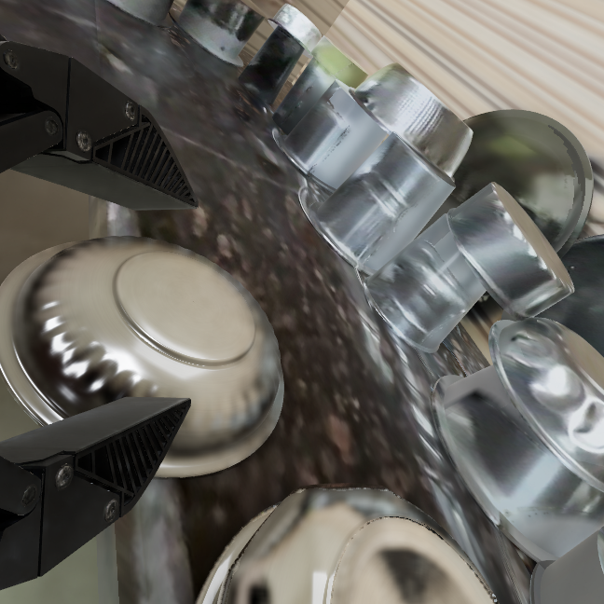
claw alignment to the round silver metal container @ x=497, y=251: 0.184 m to the right, 0.045 m up
shift to point the gripper at the spot at pixel x=473, y=584: 0.129 m to the right, 0.144 m down
claw alignment to the spot at pixel x=423, y=528: 0.105 m to the right, 0.117 m down
claw tip to the spot at pixel x=322, y=528 distance: 0.119 m
fingertips to the round silver metal container @ x=497, y=251 along approach axis: 0.251 m
